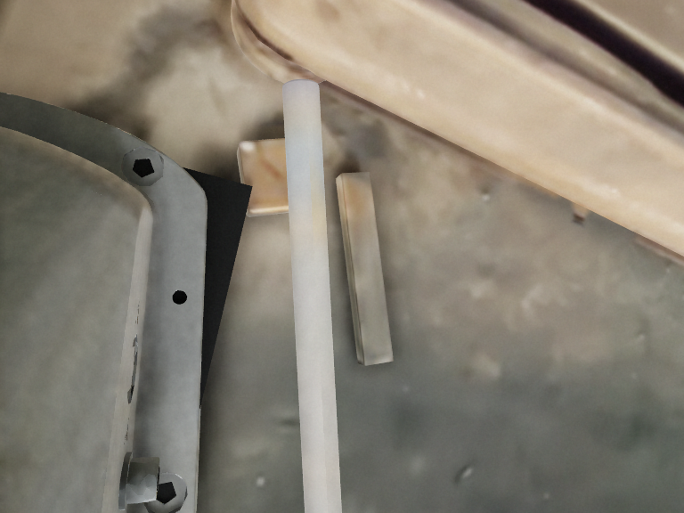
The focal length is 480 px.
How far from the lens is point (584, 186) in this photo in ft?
0.851

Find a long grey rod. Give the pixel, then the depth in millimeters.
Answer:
(313, 345), 141 millimeters

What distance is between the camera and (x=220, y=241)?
0.211 metres

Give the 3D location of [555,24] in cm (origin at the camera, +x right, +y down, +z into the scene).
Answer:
(9.2, -10.0, 20.9)

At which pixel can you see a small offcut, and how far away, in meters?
(372,306), 0.235 meters

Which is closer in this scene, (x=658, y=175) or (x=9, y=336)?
(x=9, y=336)

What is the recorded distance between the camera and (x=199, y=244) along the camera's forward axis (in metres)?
0.207

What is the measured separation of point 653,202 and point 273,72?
20.7 centimetres

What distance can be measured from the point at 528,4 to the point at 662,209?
134 millimetres

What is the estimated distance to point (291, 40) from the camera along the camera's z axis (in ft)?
0.724

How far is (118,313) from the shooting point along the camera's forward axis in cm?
13.8

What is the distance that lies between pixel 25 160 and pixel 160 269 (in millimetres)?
72

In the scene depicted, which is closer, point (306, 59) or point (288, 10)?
point (288, 10)

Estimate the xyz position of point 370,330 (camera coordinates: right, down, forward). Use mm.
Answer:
(13, 36, 233)

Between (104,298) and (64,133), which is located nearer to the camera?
(104,298)

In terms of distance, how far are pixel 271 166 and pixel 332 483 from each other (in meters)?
0.140

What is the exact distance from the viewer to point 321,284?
0.143m

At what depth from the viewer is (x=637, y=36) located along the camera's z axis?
22.2cm

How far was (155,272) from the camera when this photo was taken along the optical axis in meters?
0.200
